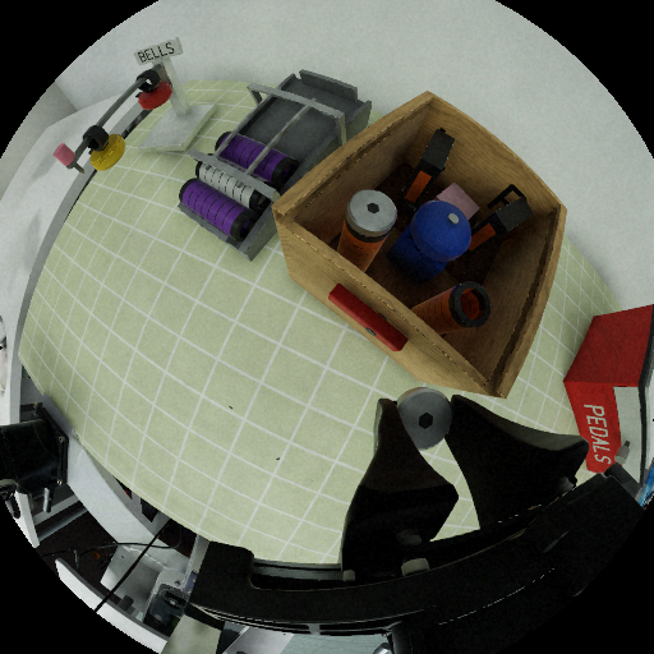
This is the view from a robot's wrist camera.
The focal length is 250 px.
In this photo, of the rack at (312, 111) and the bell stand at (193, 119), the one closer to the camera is the rack.
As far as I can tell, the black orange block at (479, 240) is 179 mm from the camera.
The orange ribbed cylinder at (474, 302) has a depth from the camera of 153 mm.
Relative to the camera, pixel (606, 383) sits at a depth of 165 mm.
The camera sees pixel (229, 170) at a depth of 174 mm.
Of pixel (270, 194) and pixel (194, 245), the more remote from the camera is pixel (194, 245).
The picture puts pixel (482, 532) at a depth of 34 mm.
